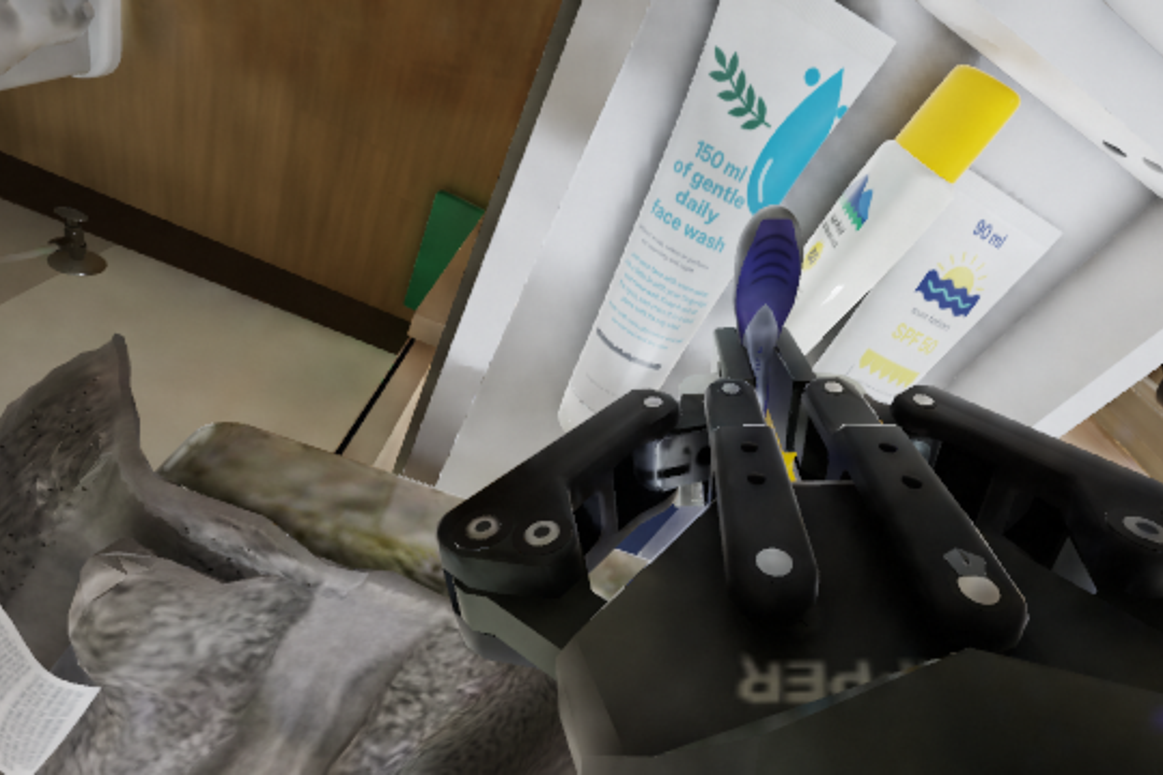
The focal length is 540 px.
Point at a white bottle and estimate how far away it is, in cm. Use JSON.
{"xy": [907, 203], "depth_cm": 18.1}
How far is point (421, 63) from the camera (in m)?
0.808
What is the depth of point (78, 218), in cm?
76.4
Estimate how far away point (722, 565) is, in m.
0.081
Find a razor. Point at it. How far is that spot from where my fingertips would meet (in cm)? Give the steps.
Where the fingertips would meet: at (749, 353), depth ≈ 16.9 cm
Razor: at (757, 308), depth ≈ 14.5 cm
Ahead = object depth - fingertip depth = 14.5 - 16.9 = -2.4 cm
Right of the fingertips ≈ -0.2 cm
Down from the fingertips ≈ -1.1 cm
Total distance = √(ahead² + right² + down²) = √((-2.4)² + (-0.2)² + (-1.1)²) = 2.6 cm
